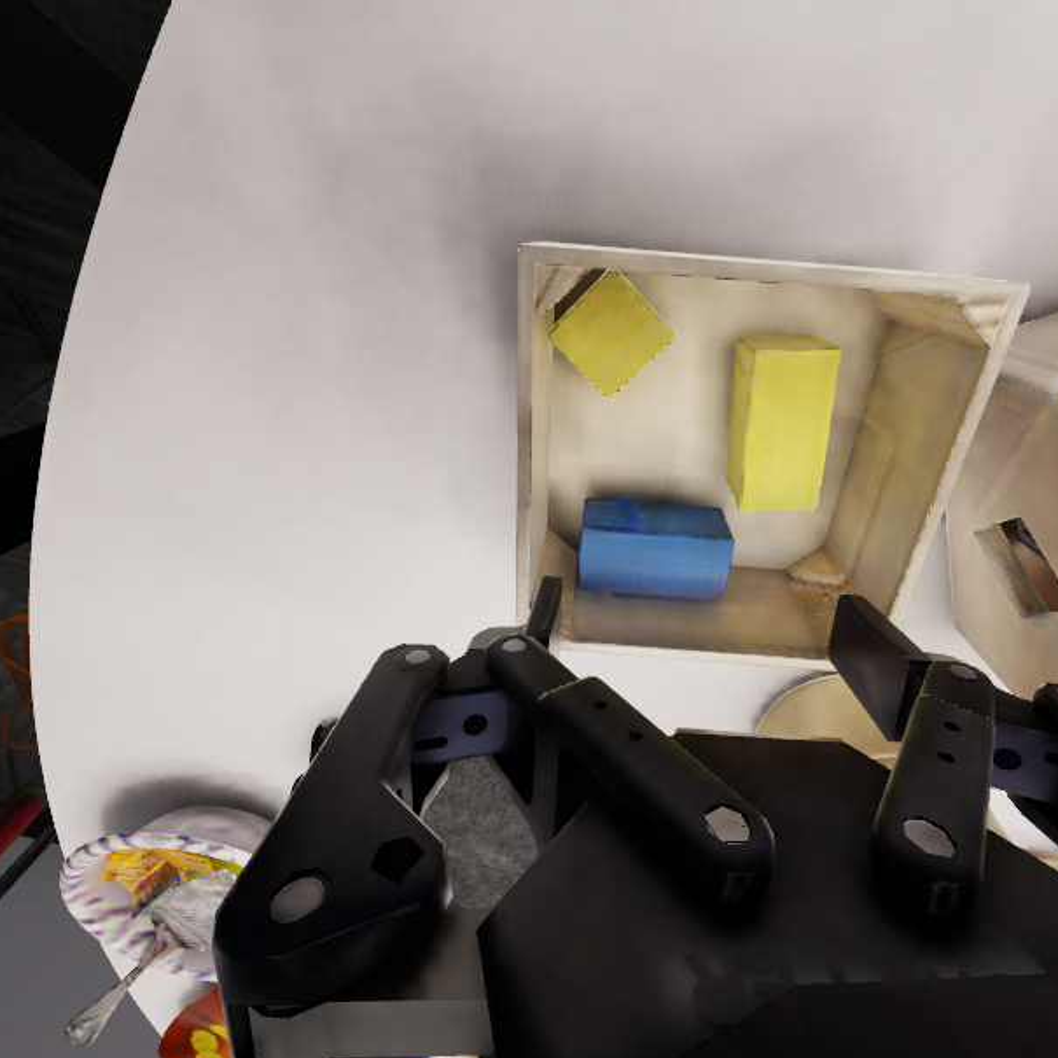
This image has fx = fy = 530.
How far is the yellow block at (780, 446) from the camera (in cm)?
19.0
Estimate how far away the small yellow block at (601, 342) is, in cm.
16.6
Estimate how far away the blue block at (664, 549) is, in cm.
20.6
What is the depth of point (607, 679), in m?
0.278
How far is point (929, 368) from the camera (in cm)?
16.8
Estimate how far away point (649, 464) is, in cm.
22.1
